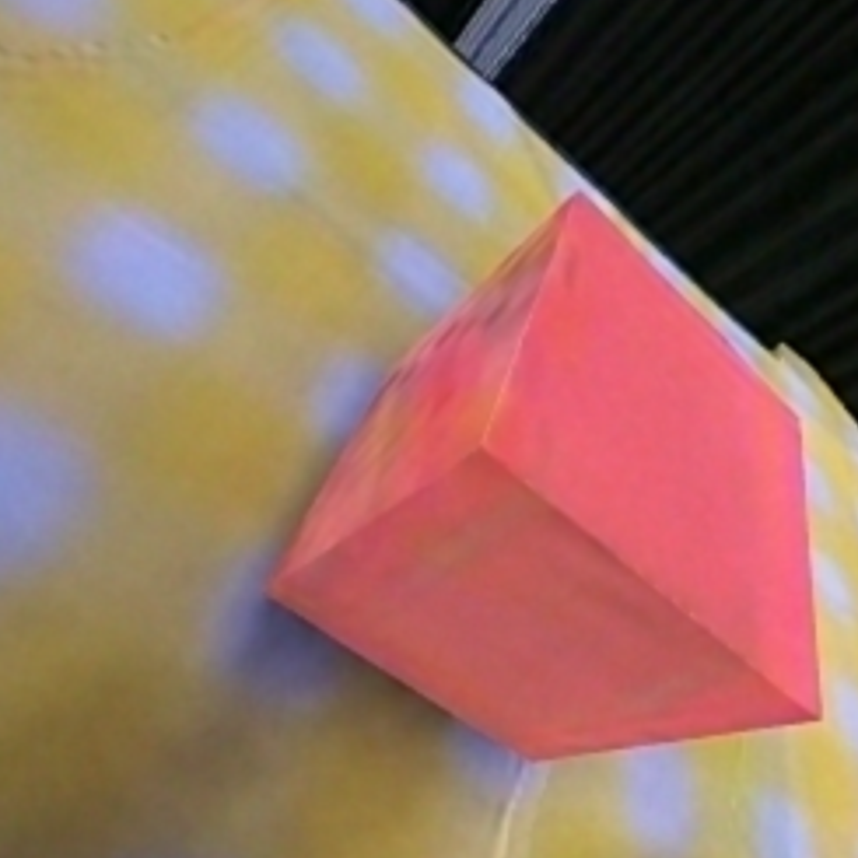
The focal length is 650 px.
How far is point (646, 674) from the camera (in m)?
0.103
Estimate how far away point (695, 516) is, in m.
0.099
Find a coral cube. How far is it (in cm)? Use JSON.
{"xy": [530, 537], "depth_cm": 8.6}
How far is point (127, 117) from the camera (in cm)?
14.6
